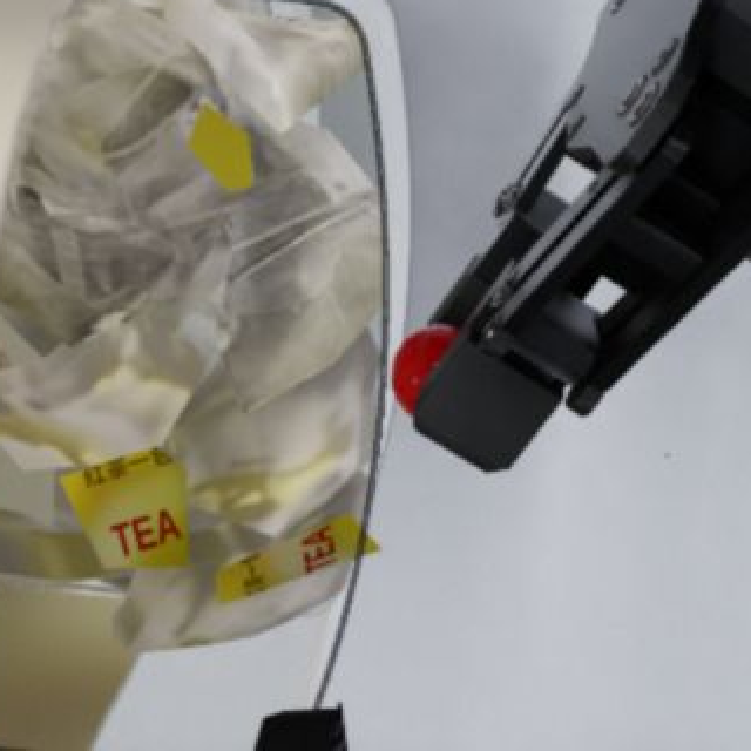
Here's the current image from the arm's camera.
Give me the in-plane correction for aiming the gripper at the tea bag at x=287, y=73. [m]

0.044 metres left, 0.055 metres up.

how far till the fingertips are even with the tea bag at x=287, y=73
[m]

0.083 metres.

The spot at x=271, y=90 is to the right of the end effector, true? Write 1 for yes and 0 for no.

0

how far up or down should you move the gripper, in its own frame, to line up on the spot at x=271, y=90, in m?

0.054 metres up.

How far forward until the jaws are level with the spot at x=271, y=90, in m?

0.079 metres.

